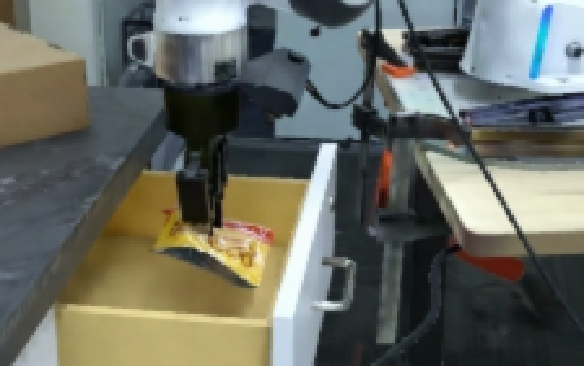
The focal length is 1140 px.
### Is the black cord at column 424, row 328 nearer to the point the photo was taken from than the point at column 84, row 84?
Yes.

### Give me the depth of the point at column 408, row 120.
Approx. 109.6 cm.

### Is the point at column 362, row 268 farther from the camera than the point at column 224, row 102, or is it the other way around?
The point at column 362, row 268.

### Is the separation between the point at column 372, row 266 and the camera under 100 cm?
No.

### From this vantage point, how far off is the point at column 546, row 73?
Approx. 118.5 cm.

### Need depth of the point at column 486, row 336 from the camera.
Approx. 258.3 cm.

